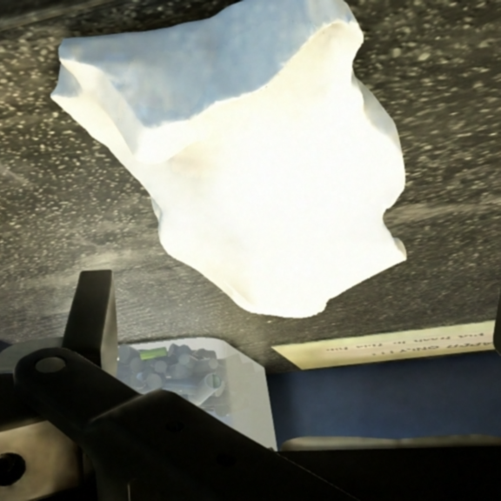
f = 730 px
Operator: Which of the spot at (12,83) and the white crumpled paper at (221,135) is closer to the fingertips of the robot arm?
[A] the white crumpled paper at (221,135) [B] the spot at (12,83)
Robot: A
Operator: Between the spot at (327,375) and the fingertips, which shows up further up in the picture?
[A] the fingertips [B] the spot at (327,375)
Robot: A
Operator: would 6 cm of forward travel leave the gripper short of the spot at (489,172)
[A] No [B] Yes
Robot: B
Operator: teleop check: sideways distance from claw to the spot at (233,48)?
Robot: 1.3 cm left
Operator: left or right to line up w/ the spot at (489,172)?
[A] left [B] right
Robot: B
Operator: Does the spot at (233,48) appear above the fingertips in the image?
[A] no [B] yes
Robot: B
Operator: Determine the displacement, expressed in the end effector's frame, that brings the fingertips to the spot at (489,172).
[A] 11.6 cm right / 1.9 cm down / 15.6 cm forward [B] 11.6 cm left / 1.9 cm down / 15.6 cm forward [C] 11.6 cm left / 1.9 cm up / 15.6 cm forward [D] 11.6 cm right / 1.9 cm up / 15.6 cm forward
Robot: A
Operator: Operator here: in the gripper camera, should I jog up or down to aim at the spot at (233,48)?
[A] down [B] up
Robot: B
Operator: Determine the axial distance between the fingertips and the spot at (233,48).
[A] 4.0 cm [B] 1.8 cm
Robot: A
